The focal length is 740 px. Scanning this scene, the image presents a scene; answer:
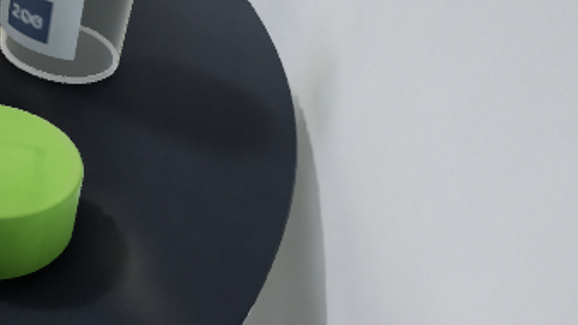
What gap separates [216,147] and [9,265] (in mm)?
101

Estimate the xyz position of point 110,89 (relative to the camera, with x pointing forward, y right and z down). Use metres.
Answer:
(0.274, -0.067, -0.027)

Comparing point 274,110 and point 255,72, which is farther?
point 255,72

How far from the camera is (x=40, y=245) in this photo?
18.5 centimetres

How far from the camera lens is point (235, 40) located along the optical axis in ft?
1.118

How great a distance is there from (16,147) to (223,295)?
70 mm

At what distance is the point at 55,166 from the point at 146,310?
45 millimetres

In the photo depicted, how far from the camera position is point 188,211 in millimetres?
233

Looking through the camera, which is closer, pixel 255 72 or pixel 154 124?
pixel 154 124

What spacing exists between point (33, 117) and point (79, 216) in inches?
1.25

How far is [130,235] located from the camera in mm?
216

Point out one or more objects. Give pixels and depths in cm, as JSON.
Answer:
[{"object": "small clear jar", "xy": [41, 0], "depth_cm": 24.7}]

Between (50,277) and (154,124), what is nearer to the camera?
(50,277)

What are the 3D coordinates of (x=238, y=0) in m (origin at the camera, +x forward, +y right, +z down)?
(0.377, -0.026, -0.080)

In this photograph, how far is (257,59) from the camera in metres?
0.333

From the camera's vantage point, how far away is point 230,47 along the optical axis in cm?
33.4

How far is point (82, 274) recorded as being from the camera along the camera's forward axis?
19.7 cm

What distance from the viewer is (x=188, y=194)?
0.240m
